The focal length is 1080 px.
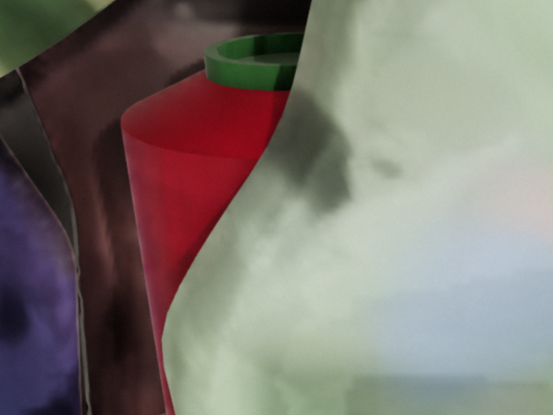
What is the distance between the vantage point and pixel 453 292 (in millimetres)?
170

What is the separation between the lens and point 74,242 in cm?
30.0

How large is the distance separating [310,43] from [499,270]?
54 millimetres

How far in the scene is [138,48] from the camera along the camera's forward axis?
27.5 cm

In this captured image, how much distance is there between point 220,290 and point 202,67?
4.09 inches

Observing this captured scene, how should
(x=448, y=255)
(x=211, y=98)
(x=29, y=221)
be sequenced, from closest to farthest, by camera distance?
(x=448, y=255) → (x=211, y=98) → (x=29, y=221)

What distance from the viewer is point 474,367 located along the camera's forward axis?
171mm

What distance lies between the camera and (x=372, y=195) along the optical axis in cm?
17.1

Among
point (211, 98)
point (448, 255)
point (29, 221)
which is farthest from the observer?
point (29, 221)

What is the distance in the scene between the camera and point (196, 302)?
7.41 inches

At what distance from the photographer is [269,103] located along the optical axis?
0.21 m

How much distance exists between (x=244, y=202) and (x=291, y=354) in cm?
3.2

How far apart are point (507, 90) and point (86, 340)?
0.17m

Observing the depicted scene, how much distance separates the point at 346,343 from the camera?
0.565 feet

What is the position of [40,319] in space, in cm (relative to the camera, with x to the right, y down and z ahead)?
(-5.9, 2.8, 26.9)

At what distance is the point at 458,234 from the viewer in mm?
170

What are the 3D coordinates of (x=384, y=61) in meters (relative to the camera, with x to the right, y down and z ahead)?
(0.017, -0.023, 0.171)

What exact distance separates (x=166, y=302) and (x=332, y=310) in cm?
6.3

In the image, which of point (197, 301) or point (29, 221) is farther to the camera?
point (29, 221)

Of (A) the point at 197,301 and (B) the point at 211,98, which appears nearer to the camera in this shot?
(A) the point at 197,301

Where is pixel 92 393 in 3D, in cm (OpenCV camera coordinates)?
(-5.3, 5.3, 30.9)
